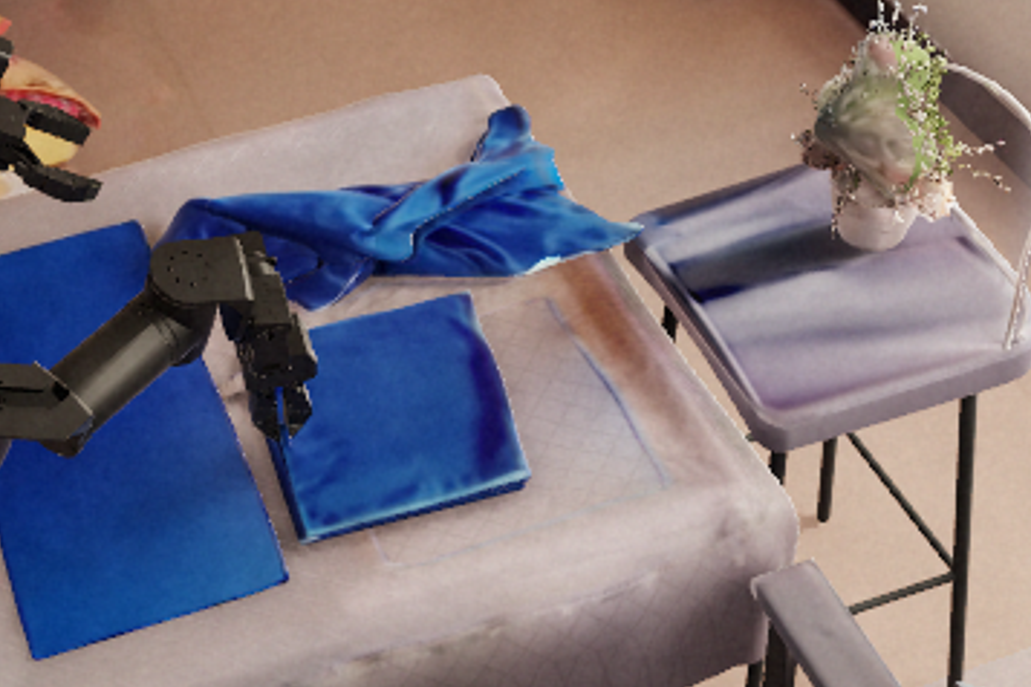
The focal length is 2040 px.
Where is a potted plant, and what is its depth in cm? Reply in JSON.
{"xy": [867, 134], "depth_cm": 241.0}
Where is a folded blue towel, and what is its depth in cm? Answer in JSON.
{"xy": [408, 379], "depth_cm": 240.6}
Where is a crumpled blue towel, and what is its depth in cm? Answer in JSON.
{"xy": [345, 246], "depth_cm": 253.5}
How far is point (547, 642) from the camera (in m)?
2.202
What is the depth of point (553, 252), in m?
2.557
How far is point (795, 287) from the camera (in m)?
2.512
